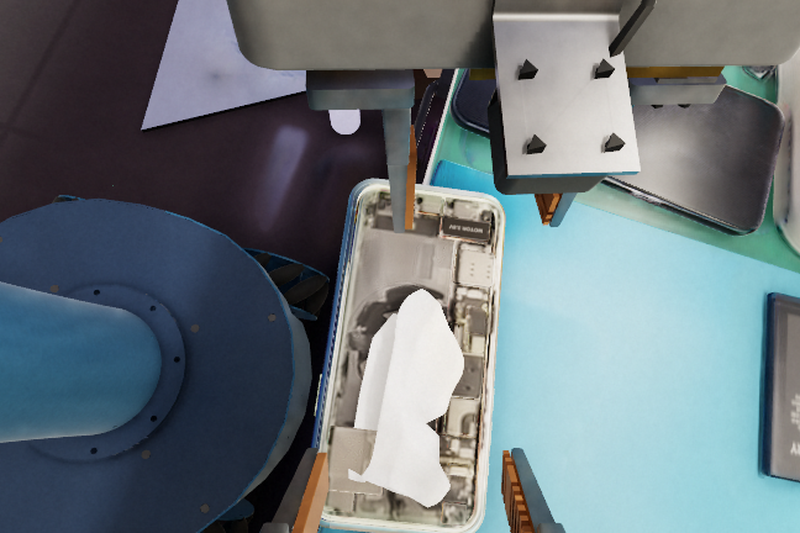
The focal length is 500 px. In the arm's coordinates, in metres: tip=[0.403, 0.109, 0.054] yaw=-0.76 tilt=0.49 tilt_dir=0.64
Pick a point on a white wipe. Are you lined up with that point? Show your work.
White wipe: at (415, 371)
Going straight down, the gripper lands at: (409, 459)
Error right in the image: about 0.002 m
Error up in the image: about 0.033 m
Image right, in the arm's axes = (cos(yaw), sin(yaw)) = (cos(-0.76), sin(-0.76)) = (0.725, -0.689)
Image up, in the arm's axes = (-sin(yaw), cos(yaw)) = (0.689, 0.725)
Move = error right * image right + error up * image up = 0.002 * (0.725, -0.689) + 0.033 * (0.689, 0.725) = (0.024, 0.023) m
Goal = tip + move = (0.403, 0.109) + (0.024, 0.023) = (0.427, 0.132) m
Length of the move = sqrt(0.024^2 + 0.023^2) = 0.033 m
Lined up (within 0.02 m)? 0.033 >= 0.02, so no
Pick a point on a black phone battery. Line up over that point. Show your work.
Black phone battery: at (796, 454)
Going straight down, the gripper lands at: (409, 459)
Error right in the image: about 0.173 m
Error up in the image: about -0.002 m
Image right, in the arm's axes = (cos(yaw), sin(yaw)) = (cos(-0.76), sin(-0.76)) = (0.725, -0.689)
Image up, in the arm's axes = (-sin(yaw), cos(yaw)) = (0.689, 0.725)
Move = error right * image right + error up * image up = 0.173 * (0.725, -0.689) + (-0.002) * (0.689, 0.725) = (0.124, -0.121) m
Goal = tip + move = (0.403, 0.109) + (0.124, -0.121) = (0.527, -0.012) m
Length of the move = sqrt(0.124^2 + (-0.121)^2) = 0.173 m
Lined up before the move (within 0.02 m)? 0.173 >= 0.02, so no
